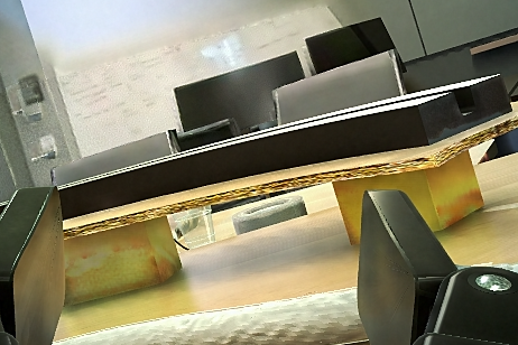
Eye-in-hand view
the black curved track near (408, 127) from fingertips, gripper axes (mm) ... right by 93, then down by 48, then forward by 255
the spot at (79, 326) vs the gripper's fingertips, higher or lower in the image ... lower
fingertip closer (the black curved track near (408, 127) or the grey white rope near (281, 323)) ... grey white rope
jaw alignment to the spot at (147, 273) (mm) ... left by 34, then down by 167
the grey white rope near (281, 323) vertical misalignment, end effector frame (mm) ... down by 85
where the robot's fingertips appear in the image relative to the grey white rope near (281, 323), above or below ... above
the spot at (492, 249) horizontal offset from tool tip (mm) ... right by 118
